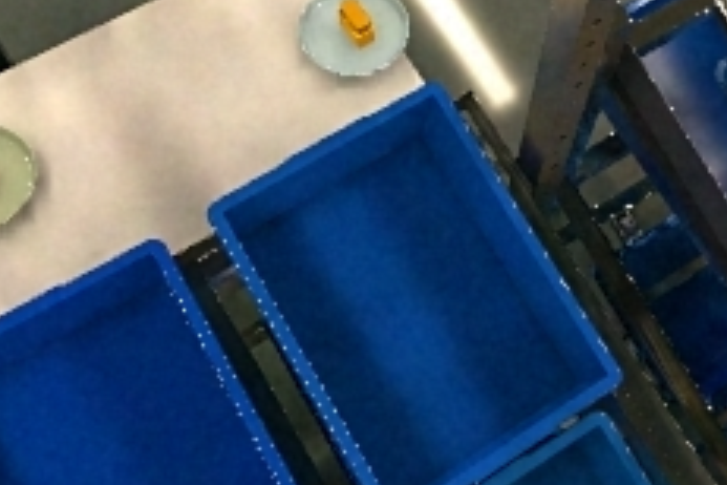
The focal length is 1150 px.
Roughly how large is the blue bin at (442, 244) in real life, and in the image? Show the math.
Actual size ≈ 48.1 cm
Edge pixels: (321, 139), (509, 460)
Size in pixels = √((509 - 321)² + (460 - 139)²) = 372 px
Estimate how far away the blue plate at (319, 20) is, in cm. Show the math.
Actual size ≈ 18.2 cm
Edge pixels: (299, 28), (408, 28)
Size in pixels = 408 - 299 = 109 px
Distance = focal length × actual size / size in pixels = 1150 × 18.2 / 109 = 192.0 cm
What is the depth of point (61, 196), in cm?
178.8
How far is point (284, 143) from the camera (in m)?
1.848
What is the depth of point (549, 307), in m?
1.583
